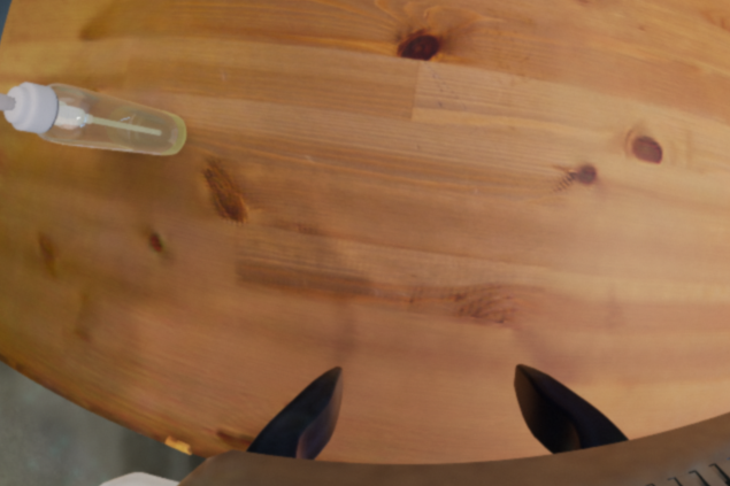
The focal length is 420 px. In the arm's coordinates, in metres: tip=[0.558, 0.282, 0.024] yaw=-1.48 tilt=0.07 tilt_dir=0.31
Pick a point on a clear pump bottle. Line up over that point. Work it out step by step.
Clear pump bottle: at (135, 133)
Going straight down, the gripper lands at: (423, 308)
Error right in the image ≈ -0.192 m
Error up in the image ≈ 0.127 m
Image right, in the arm's axes = (cos(yaw), sin(yaw)) = (cos(-1.48), sin(-1.48)) = (0.091, -0.996)
Image up, in the arm's axes = (-sin(yaw), cos(yaw)) = (0.996, 0.091)
Move = error right · image right + error up · image up = -0.192 · (0.091, -0.996) + 0.127 · (0.996, 0.091) = (0.109, 0.203) m
Goal = tip + move = (0.558, 0.282) + (0.109, 0.203) = (0.667, 0.485) m
Length of the move = √(0.109² + 0.203²) = 0.230 m
Lined up before moving (within 0.02 m)? 0.230 ≥ 0.02, so no
